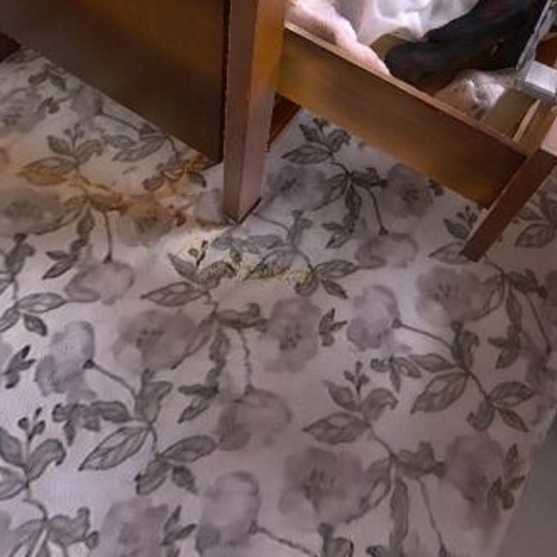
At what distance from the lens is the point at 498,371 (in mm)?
652

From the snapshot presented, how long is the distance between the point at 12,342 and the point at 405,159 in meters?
0.393

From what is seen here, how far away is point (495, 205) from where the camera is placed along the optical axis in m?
0.497

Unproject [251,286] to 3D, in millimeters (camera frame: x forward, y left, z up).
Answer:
(650, 29, -3)

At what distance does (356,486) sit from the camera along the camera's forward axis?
0.598m

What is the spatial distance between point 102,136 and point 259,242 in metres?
0.219

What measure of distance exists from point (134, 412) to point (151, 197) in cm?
21.9

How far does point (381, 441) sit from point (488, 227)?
218 mm

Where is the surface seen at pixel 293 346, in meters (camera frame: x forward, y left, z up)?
(0.637, -0.013, -0.059)

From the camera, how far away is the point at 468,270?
2.274ft

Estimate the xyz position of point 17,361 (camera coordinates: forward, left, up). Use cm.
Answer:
(60.1, 23.8, -7.0)

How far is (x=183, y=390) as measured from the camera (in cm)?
60.8

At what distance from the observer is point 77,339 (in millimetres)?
616

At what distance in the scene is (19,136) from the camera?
0.691 meters

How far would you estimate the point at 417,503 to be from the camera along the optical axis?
23.58 inches

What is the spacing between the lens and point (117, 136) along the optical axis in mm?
705

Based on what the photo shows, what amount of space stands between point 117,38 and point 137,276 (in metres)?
0.235
